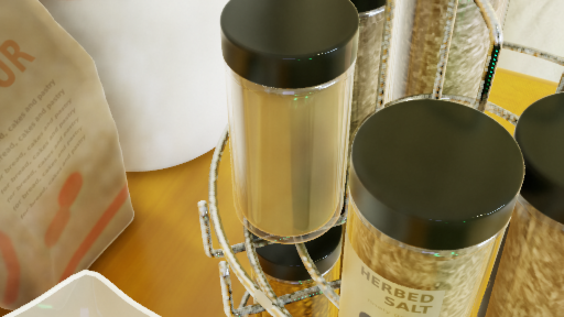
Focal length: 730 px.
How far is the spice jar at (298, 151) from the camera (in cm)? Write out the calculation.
Real span ≈ 4.1 cm
Edges: (230, 150), (347, 152)
Apparent span = √((347 − 230)² + (152 − 150)²) = 117 px
Depth = focal length × real span ÷ apparent span = 730 × 4.1 ÷ 117 = 25.6 cm
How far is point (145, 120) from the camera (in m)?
0.474
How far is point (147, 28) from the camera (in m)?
0.416
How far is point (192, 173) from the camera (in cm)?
51.7
